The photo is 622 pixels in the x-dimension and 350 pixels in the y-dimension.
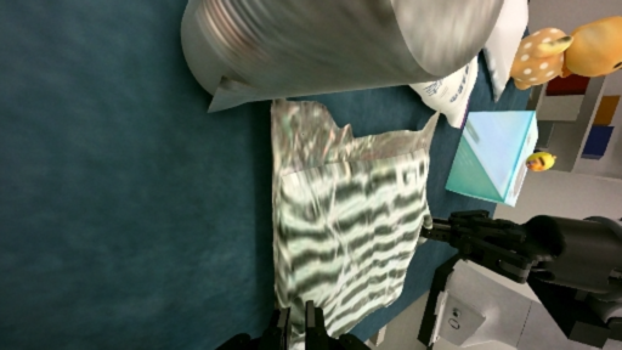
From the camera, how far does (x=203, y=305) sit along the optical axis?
6.32 inches

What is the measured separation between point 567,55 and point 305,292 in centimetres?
74.5

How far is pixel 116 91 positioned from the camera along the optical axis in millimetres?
106

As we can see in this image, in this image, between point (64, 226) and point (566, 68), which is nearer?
point (64, 226)

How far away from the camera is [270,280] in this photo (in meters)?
0.196

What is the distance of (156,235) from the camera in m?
0.131

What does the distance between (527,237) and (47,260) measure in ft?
1.337

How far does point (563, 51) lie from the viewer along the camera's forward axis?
0.476 m

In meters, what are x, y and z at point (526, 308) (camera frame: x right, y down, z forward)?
(0.445, 0.275, 0.438)

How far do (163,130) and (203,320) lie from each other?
0.470ft

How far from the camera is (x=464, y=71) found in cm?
26.1

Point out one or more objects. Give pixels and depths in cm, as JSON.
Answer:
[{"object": "small yellow toy", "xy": [541, 162], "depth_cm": 39.5}]

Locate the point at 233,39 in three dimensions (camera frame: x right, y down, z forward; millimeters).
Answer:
(-25, -44, 69)

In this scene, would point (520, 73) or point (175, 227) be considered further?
point (520, 73)

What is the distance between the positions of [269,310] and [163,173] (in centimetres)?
16.0

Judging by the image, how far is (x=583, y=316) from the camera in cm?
21.9

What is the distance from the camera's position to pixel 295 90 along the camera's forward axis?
76 millimetres

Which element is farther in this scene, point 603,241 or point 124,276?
point 603,241
